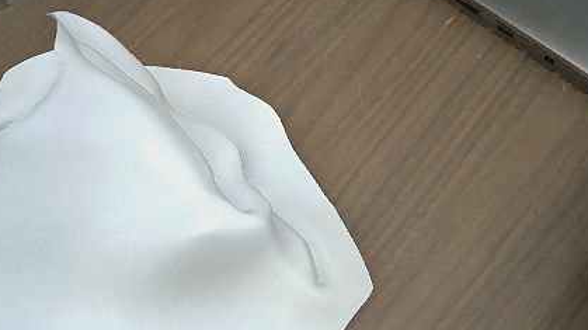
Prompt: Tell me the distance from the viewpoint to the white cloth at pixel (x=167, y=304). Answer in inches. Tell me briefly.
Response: Depth: 16.5 inches.

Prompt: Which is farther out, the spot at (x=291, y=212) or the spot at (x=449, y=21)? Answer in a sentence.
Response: The spot at (x=449, y=21) is the farther one.

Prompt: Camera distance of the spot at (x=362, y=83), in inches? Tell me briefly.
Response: 20.5 inches, roughly.

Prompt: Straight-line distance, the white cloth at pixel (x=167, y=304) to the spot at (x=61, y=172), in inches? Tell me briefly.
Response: ~2.6 inches

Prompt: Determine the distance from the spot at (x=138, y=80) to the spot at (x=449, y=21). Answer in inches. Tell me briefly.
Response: Just about 6.7 inches.

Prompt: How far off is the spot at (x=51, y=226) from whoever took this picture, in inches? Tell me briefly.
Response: Depth: 16.8 inches.

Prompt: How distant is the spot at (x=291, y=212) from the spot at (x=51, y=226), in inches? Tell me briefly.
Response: Just about 4.0 inches.

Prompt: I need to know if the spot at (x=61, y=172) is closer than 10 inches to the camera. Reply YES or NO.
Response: NO

